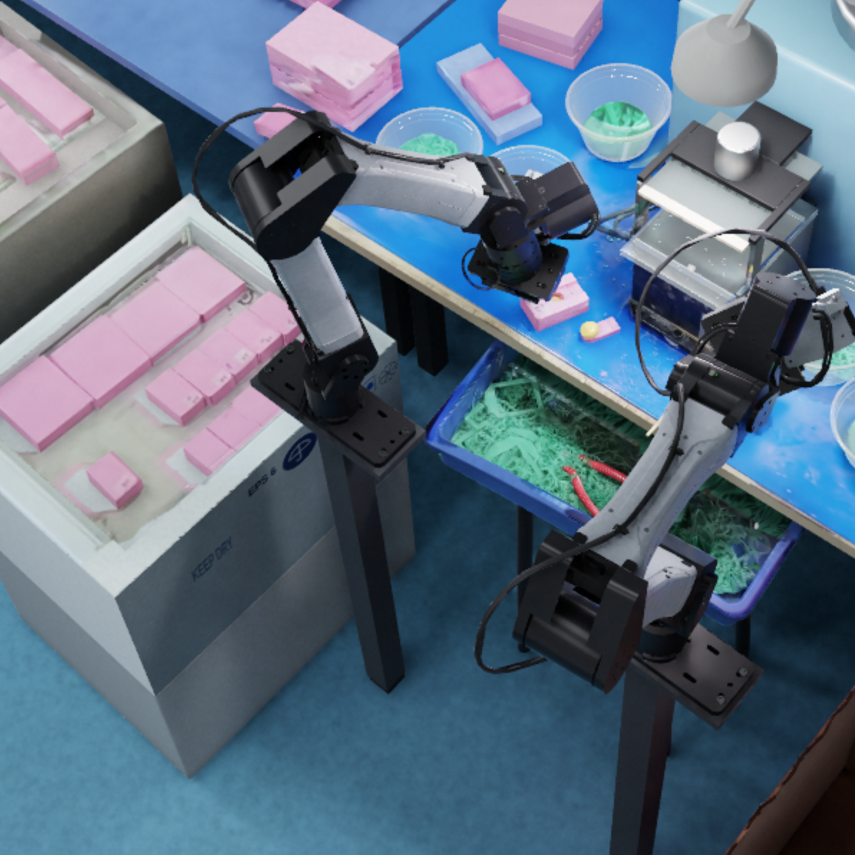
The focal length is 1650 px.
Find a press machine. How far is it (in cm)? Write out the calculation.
Position in the image: (740, 174)
Opposite edges: (650, 162), (810, 186)
Apparent span = sqrt((810 - 650)**2 + (186 - 162)**2) = 162 px
Actual span ~ 17.2 cm
Distance = focal length * actual span / apparent span = 1650 * 17.2 / 162 = 175.2 cm
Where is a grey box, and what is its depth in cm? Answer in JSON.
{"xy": [243, 672], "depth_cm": 240.0}
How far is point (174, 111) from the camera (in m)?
3.32
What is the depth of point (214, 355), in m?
2.23
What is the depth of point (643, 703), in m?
1.81
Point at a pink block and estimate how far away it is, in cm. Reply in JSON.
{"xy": [557, 20], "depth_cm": 222.2}
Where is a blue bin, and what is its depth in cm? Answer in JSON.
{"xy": [452, 416], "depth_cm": 201.7}
